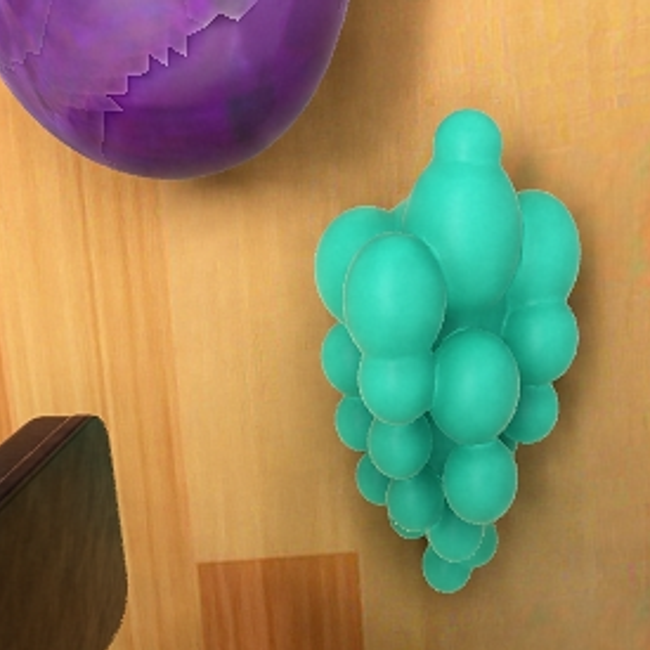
What is the up/down distance the TCP must travel in the tool frame to align with the teal bumpy toy at (433, 315), in cm? Just the number. Use signs: + is down.

-0.9

With respect to the gripper, is the point at (173, 67) located on the left or on the right?

left

Going 6 centimeters along the direction the fingers point: short of the teal bumpy toy at (433, 315) still? Return a boolean.

False

